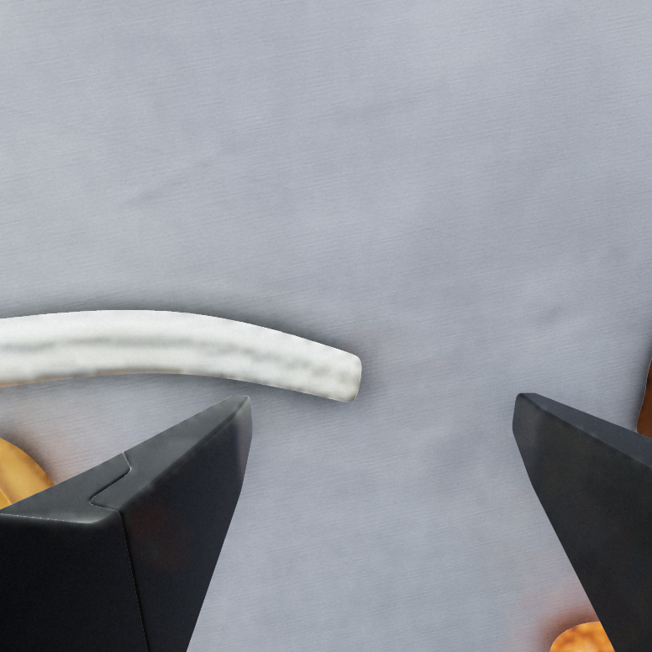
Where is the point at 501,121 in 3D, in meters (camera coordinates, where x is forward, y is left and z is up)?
(0.143, -0.056, 0.065)

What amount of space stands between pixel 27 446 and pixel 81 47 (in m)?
0.125

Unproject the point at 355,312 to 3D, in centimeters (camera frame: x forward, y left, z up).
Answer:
(15.0, -1.0, 0.4)

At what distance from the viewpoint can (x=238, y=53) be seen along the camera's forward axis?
0.473ft

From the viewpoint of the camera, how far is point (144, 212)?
15.0cm

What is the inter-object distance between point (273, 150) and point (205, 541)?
11.3cm

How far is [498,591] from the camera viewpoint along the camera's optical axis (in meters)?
0.158

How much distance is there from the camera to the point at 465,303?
14.9cm

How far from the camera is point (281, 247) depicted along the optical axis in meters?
0.149

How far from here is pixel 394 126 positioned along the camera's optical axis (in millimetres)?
144

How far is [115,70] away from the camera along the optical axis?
14.6cm

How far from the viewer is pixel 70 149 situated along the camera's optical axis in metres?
0.149

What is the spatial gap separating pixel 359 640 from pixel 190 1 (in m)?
0.217

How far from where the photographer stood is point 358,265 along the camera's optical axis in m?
0.149

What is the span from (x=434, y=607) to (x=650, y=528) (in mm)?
121

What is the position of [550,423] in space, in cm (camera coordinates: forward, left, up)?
(8.7, -4.5, -1.9)

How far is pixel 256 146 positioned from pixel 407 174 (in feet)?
0.158

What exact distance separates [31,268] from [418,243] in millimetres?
122
